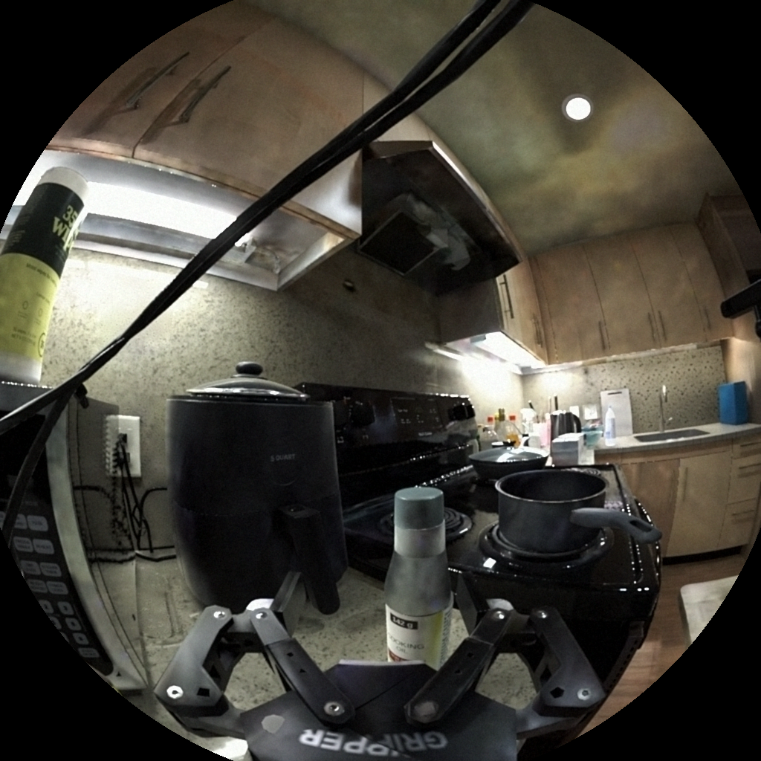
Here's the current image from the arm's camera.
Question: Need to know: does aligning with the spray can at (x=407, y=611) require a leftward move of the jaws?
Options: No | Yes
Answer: No

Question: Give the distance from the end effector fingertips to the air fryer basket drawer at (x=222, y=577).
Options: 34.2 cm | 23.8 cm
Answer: 23.8 cm

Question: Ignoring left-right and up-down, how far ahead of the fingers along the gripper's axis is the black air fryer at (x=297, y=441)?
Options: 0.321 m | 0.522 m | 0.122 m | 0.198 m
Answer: 0.198 m

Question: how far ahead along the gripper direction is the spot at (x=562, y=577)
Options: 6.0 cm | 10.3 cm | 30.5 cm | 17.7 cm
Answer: 10.3 cm

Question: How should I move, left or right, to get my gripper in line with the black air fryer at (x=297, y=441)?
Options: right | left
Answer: left

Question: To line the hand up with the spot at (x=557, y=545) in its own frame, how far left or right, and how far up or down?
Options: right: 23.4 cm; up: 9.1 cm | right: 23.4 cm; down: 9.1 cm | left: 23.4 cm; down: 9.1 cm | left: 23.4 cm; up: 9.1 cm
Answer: right: 23.4 cm; down: 9.1 cm

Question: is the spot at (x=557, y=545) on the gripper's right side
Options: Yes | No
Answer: Yes

